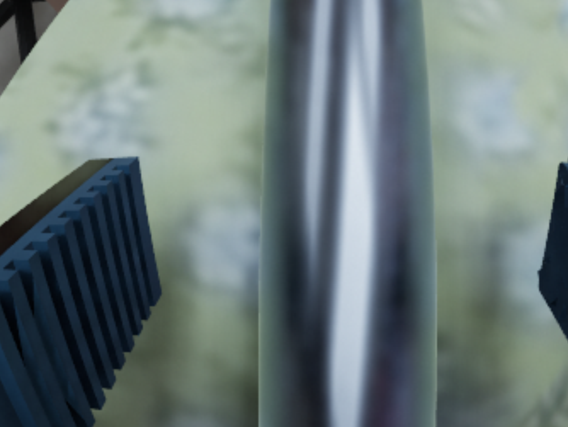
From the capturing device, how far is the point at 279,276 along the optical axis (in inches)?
3.29

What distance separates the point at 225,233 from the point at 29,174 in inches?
2.19

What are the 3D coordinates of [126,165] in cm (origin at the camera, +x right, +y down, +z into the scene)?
(-2.3, -0.7, 7.2)

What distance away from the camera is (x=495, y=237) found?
0.107m

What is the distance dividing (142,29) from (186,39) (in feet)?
0.044

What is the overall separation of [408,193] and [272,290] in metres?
0.027

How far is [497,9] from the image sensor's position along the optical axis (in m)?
0.117

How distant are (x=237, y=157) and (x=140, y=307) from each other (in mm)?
50

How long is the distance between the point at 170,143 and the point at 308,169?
0.049 meters

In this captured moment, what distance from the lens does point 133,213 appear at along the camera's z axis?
7.5 centimetres

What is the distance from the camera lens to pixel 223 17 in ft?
0.408

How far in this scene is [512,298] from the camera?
105 mm

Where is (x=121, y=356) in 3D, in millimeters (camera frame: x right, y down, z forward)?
(-23, 20, 68)

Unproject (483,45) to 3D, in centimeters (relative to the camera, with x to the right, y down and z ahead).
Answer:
(4.8, -4.2, 11.6)

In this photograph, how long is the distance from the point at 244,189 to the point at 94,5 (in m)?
0.070

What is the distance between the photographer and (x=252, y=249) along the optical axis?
11.3 cm

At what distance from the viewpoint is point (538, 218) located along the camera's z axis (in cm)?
10.7

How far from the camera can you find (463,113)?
0.113 m
